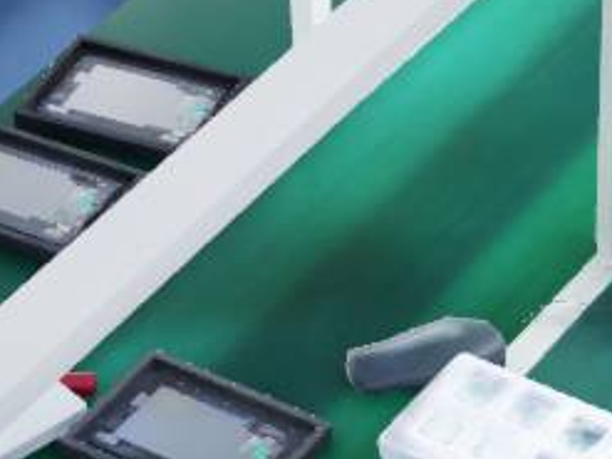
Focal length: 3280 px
How far back from the lens is pixel (370, 393) in feet? No need to be exact. Format: JSON
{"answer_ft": 15}
What's the range from the camera to pixel (182, 112) in feet? No need to be exact. Format: JSON
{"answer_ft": 16}
What's the depth of pixel (154, 55) in this frame in feet? No need to be exact. Format: JSON
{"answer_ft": 16}
Depth estimate for pixel (434, 236), please. I need it in feet. No need to be exact. Format: JSON
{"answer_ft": 15}
